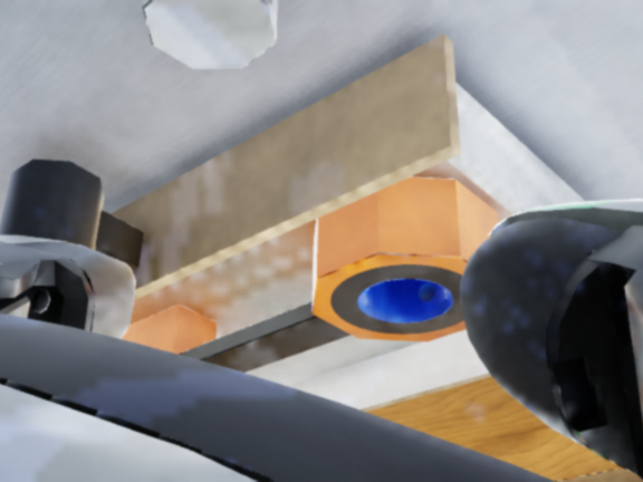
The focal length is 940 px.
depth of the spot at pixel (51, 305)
The camera is 13.0 centimeters from the spot at pixel (51, 305).
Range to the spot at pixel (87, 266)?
That's 12.3 centimeters.
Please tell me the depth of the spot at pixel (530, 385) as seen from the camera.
I'd say 12.0 centimeters.
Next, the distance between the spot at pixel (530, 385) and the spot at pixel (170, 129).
About 12.5 centimeters.
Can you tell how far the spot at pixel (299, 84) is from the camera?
Close to 20.5 centimeters.
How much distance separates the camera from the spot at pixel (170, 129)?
I'd estimate 21.9 centimeters.
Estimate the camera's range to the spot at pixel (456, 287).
22.0 centimeters from the camera.
